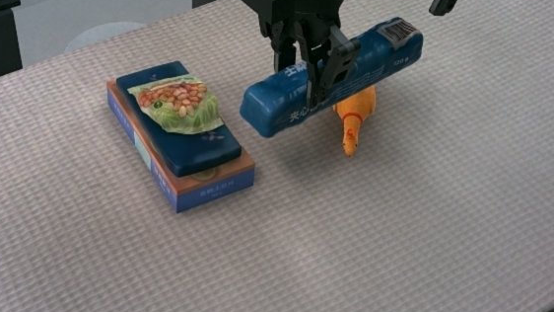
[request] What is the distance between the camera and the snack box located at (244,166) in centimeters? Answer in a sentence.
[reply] I'd say 96.8 cm.
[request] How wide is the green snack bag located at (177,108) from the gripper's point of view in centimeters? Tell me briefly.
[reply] Around 7.8 cm, I'd say.
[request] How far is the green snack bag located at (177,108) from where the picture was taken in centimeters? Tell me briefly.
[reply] Roughly 97.6 cm from the viewpoint.
